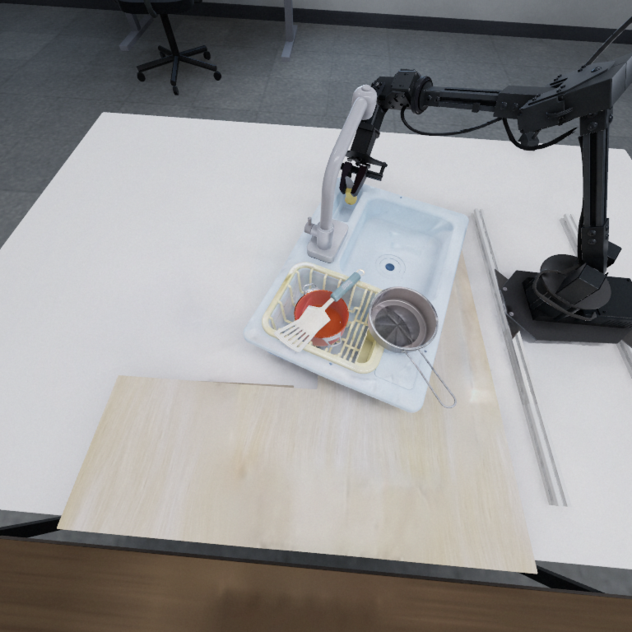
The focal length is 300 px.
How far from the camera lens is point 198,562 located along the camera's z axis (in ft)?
1.319

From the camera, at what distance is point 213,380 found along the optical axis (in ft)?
1.642

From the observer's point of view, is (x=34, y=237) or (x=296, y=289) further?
(x=34, y=237)

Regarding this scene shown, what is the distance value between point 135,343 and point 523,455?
0.669 m

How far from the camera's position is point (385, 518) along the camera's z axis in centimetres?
40.6

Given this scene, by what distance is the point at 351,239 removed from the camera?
0.549 m

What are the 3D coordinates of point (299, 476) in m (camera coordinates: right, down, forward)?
(-0.024, 0.231, 0.427)

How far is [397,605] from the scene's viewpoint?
38.6 centimetres

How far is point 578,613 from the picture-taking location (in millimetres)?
387

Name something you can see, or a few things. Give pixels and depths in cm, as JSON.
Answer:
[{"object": "metal pot", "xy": [397, 324], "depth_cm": 44.2}, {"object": "spatula", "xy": [312, 325], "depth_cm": 43.8}, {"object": "blue toy sink", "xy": [382, 228], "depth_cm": 62.2}, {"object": "yellow drying rack", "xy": [372, 356], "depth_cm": 41.8}]

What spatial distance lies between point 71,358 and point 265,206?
0.487 metres

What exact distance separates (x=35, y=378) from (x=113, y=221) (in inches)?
14.06

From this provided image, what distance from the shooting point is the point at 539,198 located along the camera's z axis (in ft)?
2.399

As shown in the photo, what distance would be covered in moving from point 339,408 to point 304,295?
0.190 m

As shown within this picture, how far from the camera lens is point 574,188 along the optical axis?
2.470ft

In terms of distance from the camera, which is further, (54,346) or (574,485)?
(54,346)

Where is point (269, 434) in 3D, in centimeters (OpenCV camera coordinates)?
(-7.1, 18.1, 45.2)

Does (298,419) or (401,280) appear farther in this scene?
(401,280)
